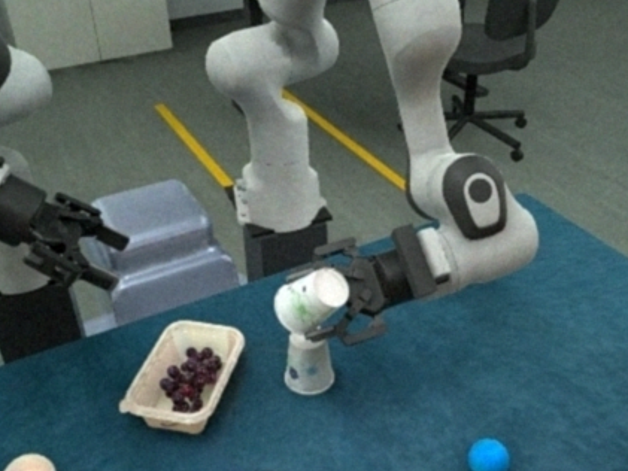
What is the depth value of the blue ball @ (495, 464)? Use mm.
857
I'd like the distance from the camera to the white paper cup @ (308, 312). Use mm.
868
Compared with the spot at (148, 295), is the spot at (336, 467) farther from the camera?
no
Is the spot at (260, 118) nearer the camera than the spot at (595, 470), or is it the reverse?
spot at (595, 470)
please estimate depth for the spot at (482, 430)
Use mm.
952
